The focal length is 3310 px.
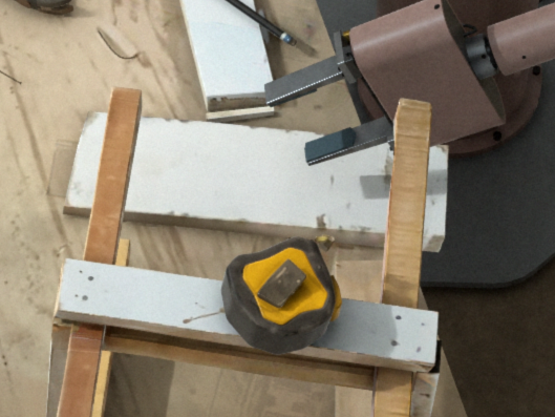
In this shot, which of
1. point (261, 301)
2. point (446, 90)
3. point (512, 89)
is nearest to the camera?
point (261, 301)

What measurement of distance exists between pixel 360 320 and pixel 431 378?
0.231 ft

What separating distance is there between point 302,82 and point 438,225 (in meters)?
0.193

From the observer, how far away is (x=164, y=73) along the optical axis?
2.934m

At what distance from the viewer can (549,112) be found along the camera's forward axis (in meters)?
3.740

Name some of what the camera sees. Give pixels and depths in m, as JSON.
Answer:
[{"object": "dark pencil", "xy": [254, 14], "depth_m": 2.937}, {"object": "yellow tape measure", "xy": [263, 301], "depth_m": 2.450}]

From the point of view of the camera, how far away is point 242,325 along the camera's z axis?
8.067 feet

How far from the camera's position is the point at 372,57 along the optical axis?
2.703 metres

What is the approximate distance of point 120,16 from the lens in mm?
2962

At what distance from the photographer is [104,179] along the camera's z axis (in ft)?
8.374

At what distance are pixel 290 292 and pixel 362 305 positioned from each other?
0.256ft

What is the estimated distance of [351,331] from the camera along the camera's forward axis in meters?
2.492

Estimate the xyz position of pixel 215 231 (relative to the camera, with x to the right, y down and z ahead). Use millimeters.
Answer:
(-53, 20, 2856)

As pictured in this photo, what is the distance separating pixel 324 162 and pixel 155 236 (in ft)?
0.526

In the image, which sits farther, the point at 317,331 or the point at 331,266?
the point at 331,266

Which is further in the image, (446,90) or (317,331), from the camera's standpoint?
(446,90)

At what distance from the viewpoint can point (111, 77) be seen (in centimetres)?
293.1

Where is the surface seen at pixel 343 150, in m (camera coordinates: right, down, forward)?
(0.056, -0.049, 2.802)
